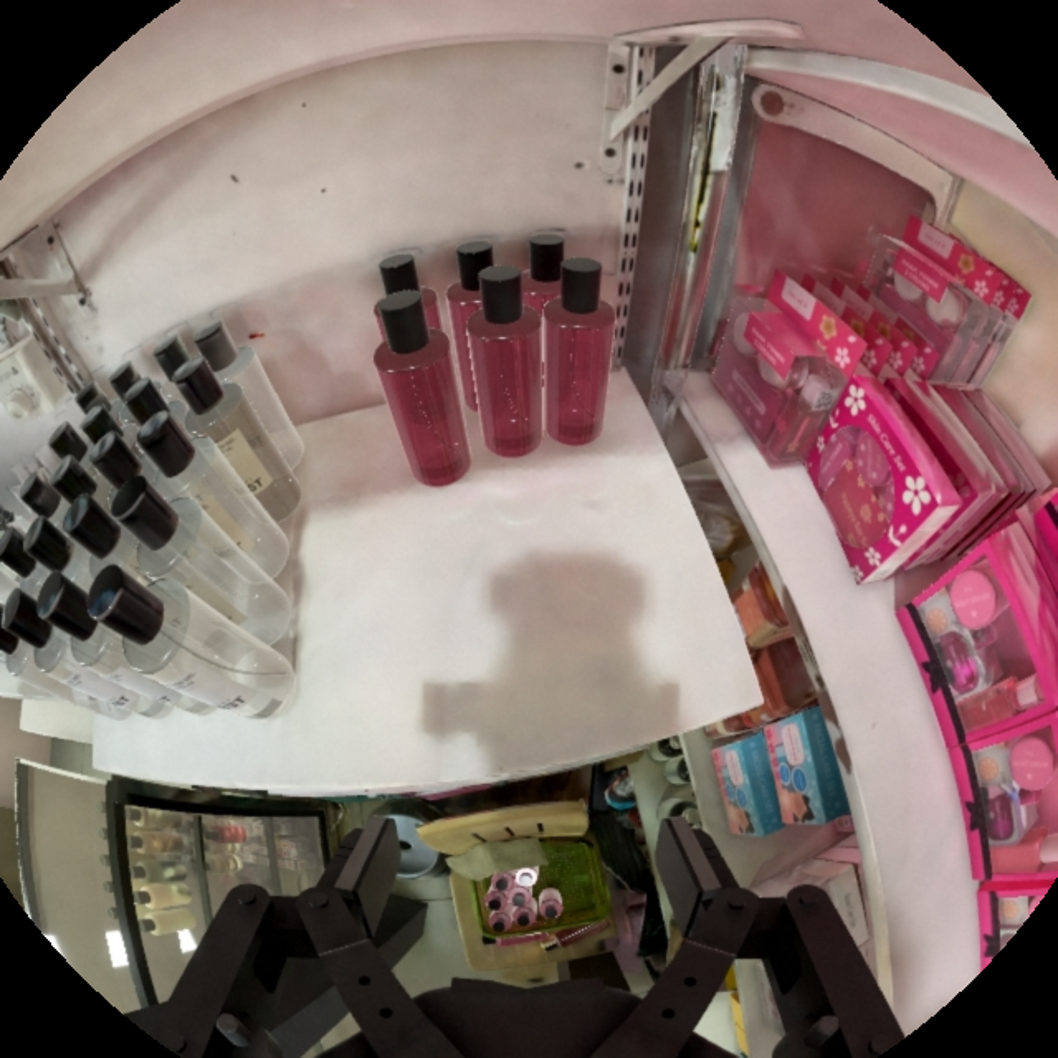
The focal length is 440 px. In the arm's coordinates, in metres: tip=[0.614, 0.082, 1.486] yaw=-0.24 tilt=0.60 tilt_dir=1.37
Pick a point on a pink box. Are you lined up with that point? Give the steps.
Pink box: at (986, 508)
Where the gripper would land if lowered straight down: (541, 786)
Error right in the picture ≈ 0.387 m
Error up in the picture ≈ 0.153 m
Picture right, in the arm's axes = (cos(yaw), sin(yaw)) = (cos(-0.24), sin(-0.24)) = (0.971, -0.238)
Picture up, in the arm's axes = (-sin(yaw), cos(yaw)) = (0.238, 0.971)
Move = error right × picture right + error up × picture up = 0.387 × (0.971, -0.238) + 0.153 × (0.238, 0.971) = (0.412, 0.056) m
Target = tip + move = (0.614, 0.082) + (0.412, 0.056) = (1.026, 0.138) m
Distance to move = √(0.412² + 0.056²) = 0.416 m
Lined up (within 0.02 m)? 0.416 ≥ 0.02, so no
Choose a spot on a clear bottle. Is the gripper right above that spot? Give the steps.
Clear bottle: at (190, 640)
Where the gripper would land if lowered straight down: (541, 786)
Error right in the picture ≈ -0.166 m
Error up in the picture ≈ 0.063 m
Picture right, in the arm's axes = (cos(yaw), sin(yaw)) = (cos(-0.24), sin(-0.24)) = (0.971, -0.238)
Picture up, in the arm's axes = (-sin(yaw), cos(yaw)) = (0.238, 0.971)
Move = error right × picture right + error up × picture up = -0.166 × (0.971, -0.238) + 0.063 × (0.238, 0.971) = (-0.146, 0.101) m
Target = tip + move = (0.614, 0.082) + (-0.146, 0.101) = (0.468, 0.183) m
Distance to move = √((-0.146)² + 0.101²) = 0.178 m
Lined up (within 0.02 m)? 0.178 ≥ 0.02, so no
